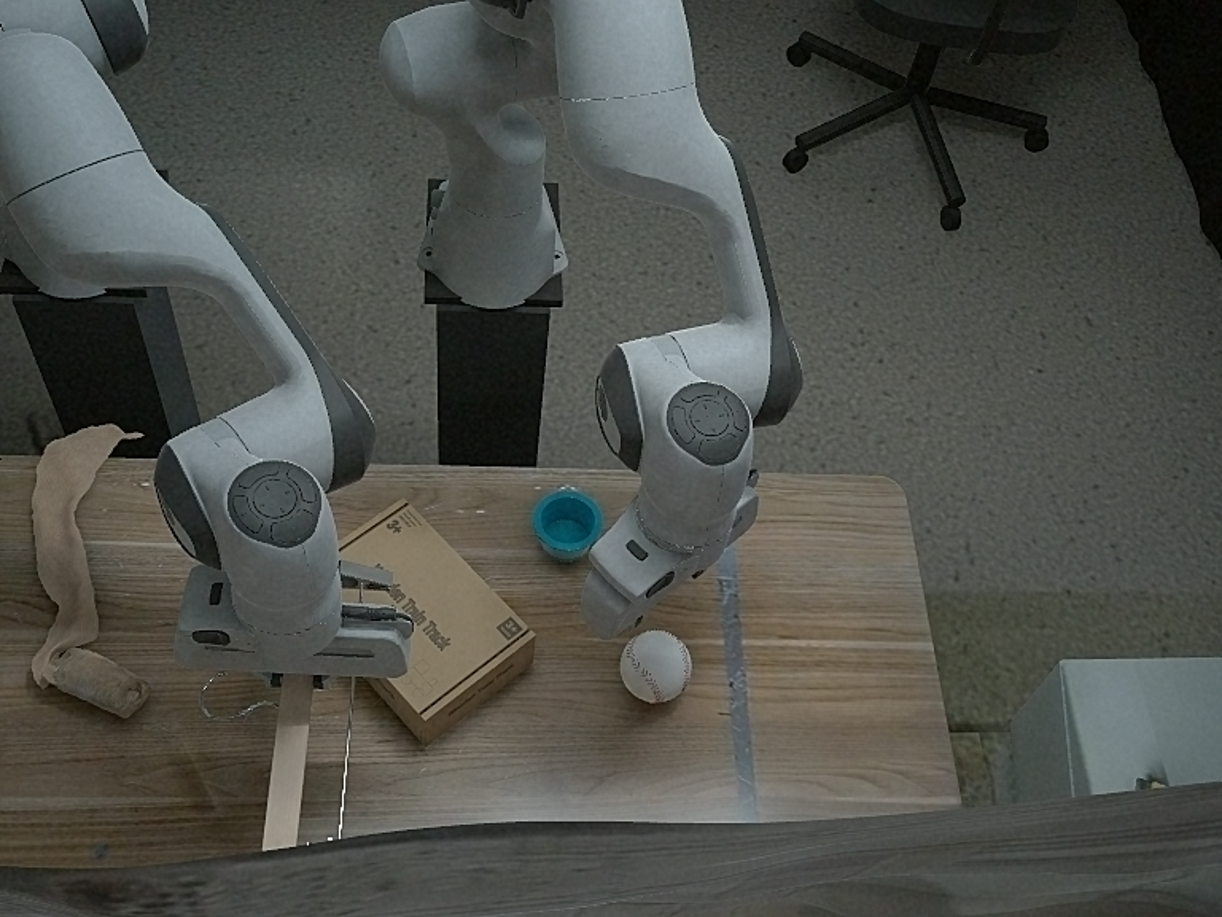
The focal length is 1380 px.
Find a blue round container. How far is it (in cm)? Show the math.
Position in the image: (560, 518)
Edge pixels: (544, 550), (587, 496)
Apparent span = sqrt((587 - 544)**2 + (550 - 496)**2) = 69 px
Real span ~ 7.5 cm
Distance from the camera = focal length * real span / apparent span = 1380 * 7.5 / 69 = 150.0 cm
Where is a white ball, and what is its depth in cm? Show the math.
Position in the image: (662, 659)
Edge pixels: (639, 633), (672, 698)
Apparent span = sqrt((672 - 639)**2 + (698 - 633)**2) = 73 px
Real span ~ 7.2 cm
Distance from the camera = focal length * real span / apparent span = 1380 * 7.2 / 73 = 136.1 cm
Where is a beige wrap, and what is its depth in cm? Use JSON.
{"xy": [89, 677], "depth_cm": 133.5}
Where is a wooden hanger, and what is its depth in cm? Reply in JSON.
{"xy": [296, 709], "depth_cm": 124.1}
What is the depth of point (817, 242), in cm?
298.5
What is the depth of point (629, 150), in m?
1.085
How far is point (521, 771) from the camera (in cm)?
136.9
